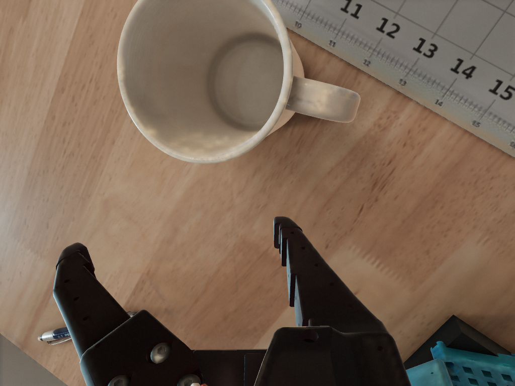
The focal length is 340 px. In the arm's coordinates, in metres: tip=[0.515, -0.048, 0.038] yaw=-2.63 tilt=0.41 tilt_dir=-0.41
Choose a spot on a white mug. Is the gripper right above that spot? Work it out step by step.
White mug: pixel (237, 97)
Spot straight below the gripper: (286, 175)
Error right in the image ~ -0.035 m
Error up in the image ~ 0.055 m
Image right, in the arm's axes = (cos(yaw), sin(yaw)) = (cos(-2.63), sin(-2.63)) = (-0.872, -0.490)
Image up, in the arm's axes = (-sin(yaw), cos(yaw)) = (0.490, -0.872)
Move = error right * image right + error up * image up = -0.035 * (-0.872, -0.490) + 0.055 * (0.490, -0.872) = (0.057, -0.031) m
New position = tip + move = (0.515, -0.048) + (0.057, -0.031) = (0.572, -0.079) m
Distance to move = sqrt(0.057**2 + (-0.031)**2) = 0.065 m
Lined up (within 0.02 m)? 0.065 >= 0.02, so no
